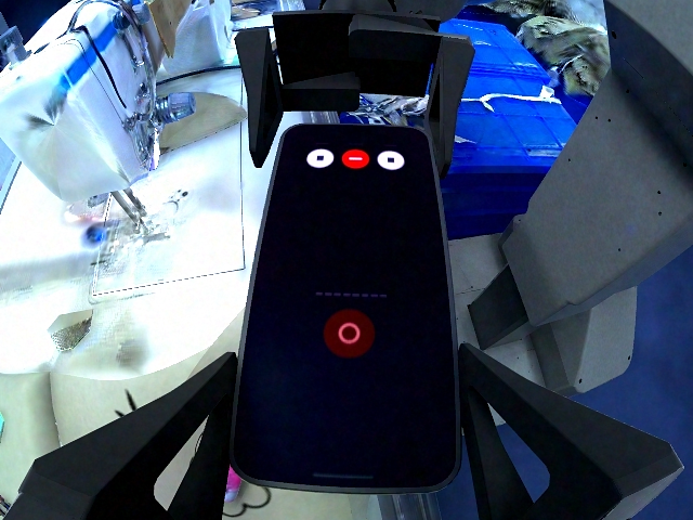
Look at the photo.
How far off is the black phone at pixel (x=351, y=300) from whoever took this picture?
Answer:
The black phone at pixel (x=351, y=300) sits about 119 mm away.
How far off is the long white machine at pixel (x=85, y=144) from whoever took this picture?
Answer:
The long white machine at pixel (x=85, y=144) sits about 182 mm away.
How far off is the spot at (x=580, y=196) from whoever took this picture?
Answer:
The spot at (x=580, y=196) sits about 368 mm away.
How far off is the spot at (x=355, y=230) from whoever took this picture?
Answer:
The spot at (x=355, y=230) sits about 133 mm away.
